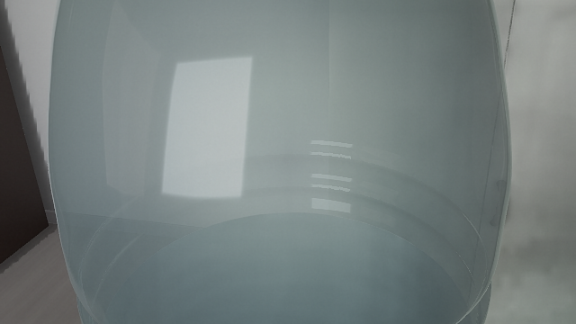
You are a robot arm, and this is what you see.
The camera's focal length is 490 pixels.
From where the picture was taken, the spot at column 508, row 55 is about 115 centimeters away.
A straight line from the spot at column 575, row 192 to the spot at column 508, row 55 would be 40 centimeters long.
Looking through the camera, the spot at column 575, row 192 is about 124 centimeters away.
Of the spot at column 518, row 30 and the spot at column 512, row 252, the more remote from the camera is the spot at column 512, row 252.
Measured point to point, the spot at column 508, row 317 and the spot at column 518, row 30 are 82 centimeters apart.
As far as I can tell, the spot at column 508, row 317 is 143 centimeters from the camera.
The actual distance between the spot at column 555, row 221 and the spot at column 512, row 252 is close to 14 centimeters.
